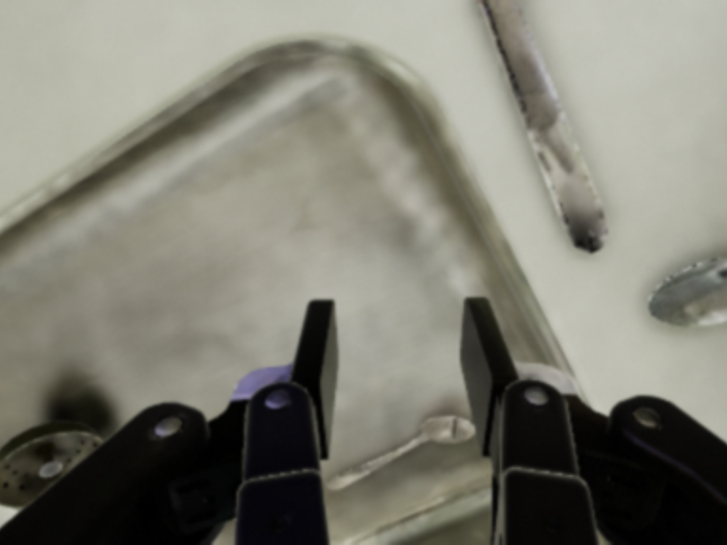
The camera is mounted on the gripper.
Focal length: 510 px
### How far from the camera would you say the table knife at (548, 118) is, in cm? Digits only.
17.1

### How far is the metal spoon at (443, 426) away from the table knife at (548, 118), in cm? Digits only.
33.2

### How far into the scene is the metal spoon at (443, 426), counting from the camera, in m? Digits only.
0.444

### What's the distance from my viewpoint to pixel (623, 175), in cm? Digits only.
18.7

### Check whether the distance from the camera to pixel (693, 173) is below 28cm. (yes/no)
Yes

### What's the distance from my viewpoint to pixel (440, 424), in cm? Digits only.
44.3

